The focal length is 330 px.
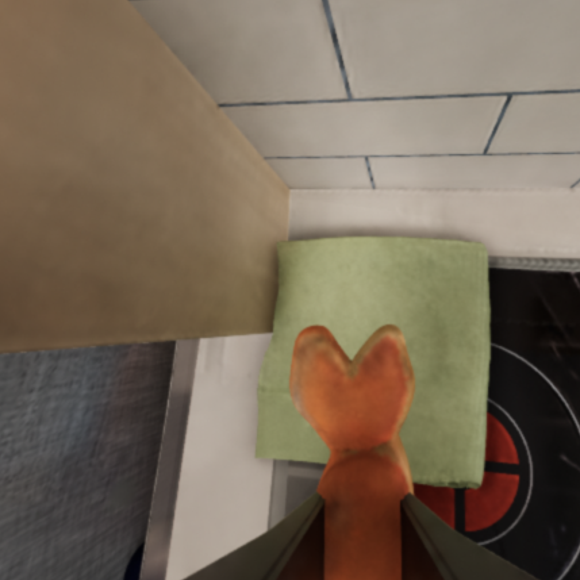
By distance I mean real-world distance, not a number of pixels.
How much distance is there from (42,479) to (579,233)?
303 mm

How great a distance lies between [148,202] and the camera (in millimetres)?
92

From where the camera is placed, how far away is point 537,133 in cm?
9.5

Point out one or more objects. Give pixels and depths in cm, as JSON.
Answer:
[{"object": "orange toy", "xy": [348, 388], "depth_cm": 8.7}]

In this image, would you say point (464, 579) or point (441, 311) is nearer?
point (464, 579)

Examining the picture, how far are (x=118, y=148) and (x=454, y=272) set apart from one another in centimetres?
12.9

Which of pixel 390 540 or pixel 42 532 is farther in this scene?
pixel 42 532

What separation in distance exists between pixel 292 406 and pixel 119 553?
20.0 centimetres

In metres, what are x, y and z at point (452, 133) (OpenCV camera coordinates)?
(0.061, -0.058, 0.105)

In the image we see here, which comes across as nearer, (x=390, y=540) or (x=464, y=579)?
(x=464, y=579)

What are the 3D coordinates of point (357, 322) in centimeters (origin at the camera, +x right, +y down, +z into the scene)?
(3.5, 1.3, 15.3)

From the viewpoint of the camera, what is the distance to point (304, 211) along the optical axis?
17.9 cm

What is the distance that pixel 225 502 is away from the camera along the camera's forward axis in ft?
0.594

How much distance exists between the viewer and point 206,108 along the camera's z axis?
4.26 inches

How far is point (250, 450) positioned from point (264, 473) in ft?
0.040

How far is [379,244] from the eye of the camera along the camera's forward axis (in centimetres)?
15.2

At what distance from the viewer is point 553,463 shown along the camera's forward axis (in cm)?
12.5

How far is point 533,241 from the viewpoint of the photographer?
0.135 metres
